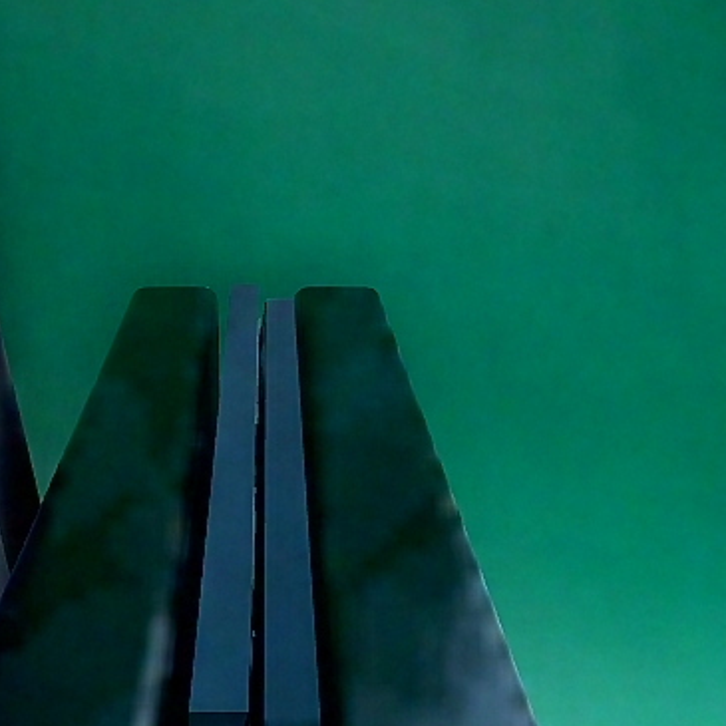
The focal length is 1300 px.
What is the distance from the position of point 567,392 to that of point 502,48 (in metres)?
0.043

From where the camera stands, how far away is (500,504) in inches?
6.15

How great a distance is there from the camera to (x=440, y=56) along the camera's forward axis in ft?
0.491

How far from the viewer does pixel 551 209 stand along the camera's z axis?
0.162 m

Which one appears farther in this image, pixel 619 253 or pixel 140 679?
pixel 619 253

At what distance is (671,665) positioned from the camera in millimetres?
177

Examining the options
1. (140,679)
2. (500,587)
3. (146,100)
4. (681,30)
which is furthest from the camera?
(681,30)

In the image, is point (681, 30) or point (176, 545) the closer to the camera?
point (176, 545)

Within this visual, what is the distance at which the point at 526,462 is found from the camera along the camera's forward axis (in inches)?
6.26

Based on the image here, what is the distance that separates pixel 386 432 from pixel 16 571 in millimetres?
22

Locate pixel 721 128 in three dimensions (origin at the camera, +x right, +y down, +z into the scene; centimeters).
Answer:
(5.0, -3.3, 18.4)

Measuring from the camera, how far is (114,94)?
12.3 centimetres

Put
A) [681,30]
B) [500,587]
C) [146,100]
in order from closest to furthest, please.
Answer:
[146,100] < [500,587] < [681,30]

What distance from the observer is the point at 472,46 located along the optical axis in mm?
153

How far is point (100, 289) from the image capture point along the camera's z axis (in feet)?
0.400

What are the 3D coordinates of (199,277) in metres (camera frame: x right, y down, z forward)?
(-0.016, -0.009, 0.129)

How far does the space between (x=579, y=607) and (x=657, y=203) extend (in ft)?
0.178

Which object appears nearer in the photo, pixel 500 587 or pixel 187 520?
pixel 187 520

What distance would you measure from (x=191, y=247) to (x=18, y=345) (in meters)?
0.021

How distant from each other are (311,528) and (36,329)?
67 millimetres

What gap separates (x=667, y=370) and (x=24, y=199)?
0.310ft

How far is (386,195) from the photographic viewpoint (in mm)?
145

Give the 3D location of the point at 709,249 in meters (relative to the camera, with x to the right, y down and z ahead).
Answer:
(0.048, -0.016, 0.182)
